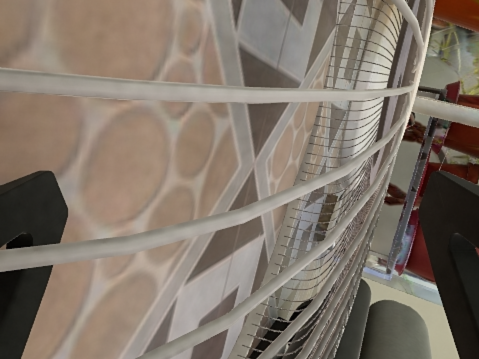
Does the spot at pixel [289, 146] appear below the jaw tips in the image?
no
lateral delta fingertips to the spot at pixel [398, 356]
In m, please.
right: 0.153
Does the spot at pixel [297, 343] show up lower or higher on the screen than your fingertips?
lower
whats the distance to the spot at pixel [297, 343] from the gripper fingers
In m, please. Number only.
0.329
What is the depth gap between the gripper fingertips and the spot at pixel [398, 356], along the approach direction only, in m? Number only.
0.124
